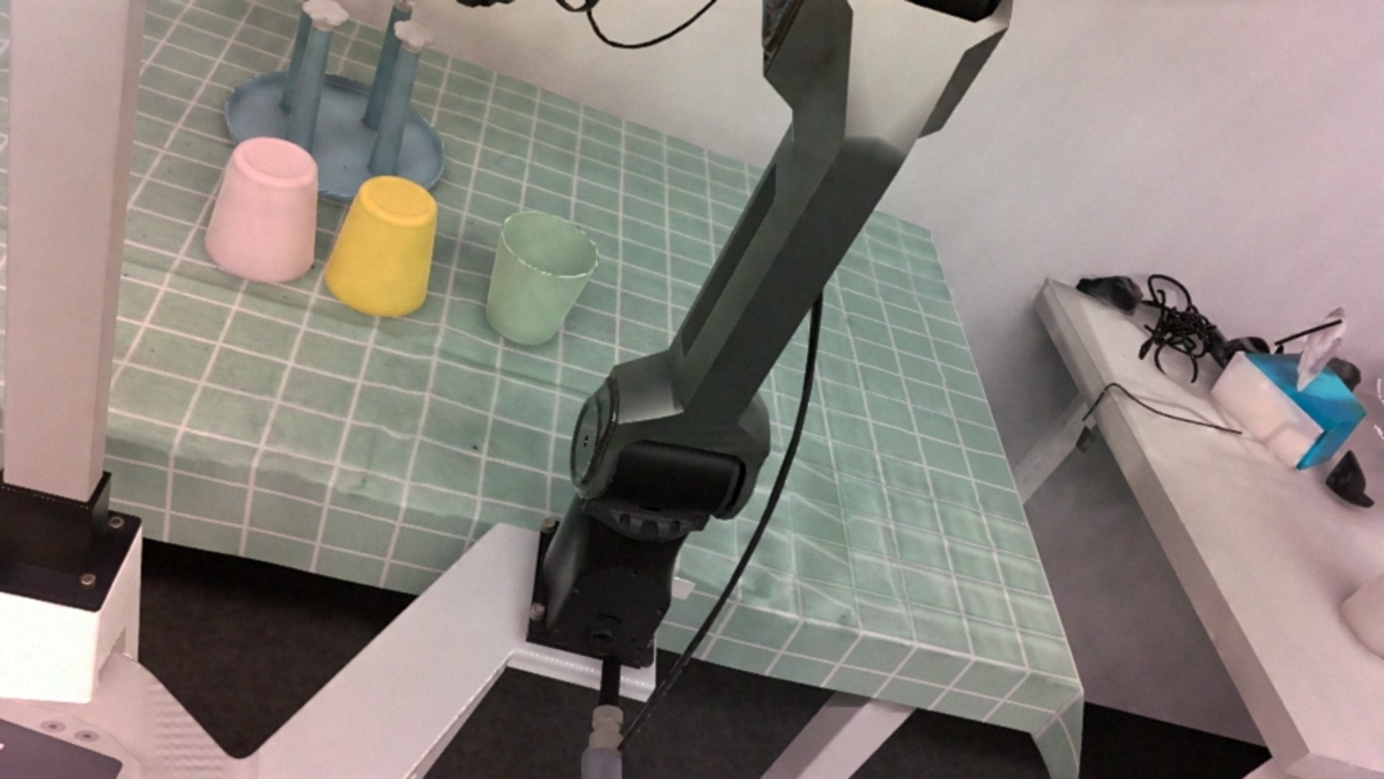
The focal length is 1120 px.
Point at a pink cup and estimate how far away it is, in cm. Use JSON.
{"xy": [273, 169], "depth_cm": 77.5}
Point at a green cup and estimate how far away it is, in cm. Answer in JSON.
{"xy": [548, 244], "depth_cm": 88.0}
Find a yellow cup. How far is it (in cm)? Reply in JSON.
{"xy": [384, 265], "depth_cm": 80.7}
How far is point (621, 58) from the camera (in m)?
1.16
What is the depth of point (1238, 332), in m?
1.40
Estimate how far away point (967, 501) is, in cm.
95.4
